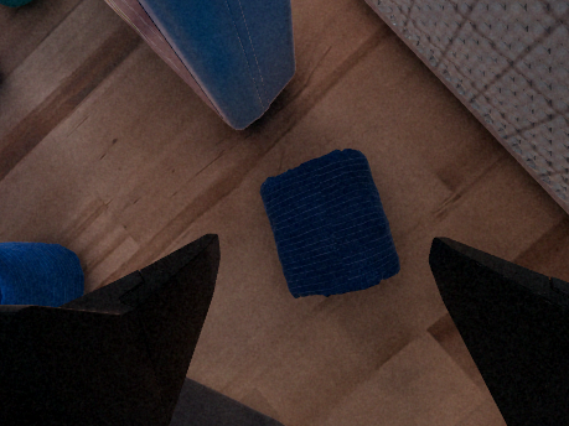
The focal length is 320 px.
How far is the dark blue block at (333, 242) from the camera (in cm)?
11.9
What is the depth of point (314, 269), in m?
0.12
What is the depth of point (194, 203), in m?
0.18
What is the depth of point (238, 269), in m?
0.17
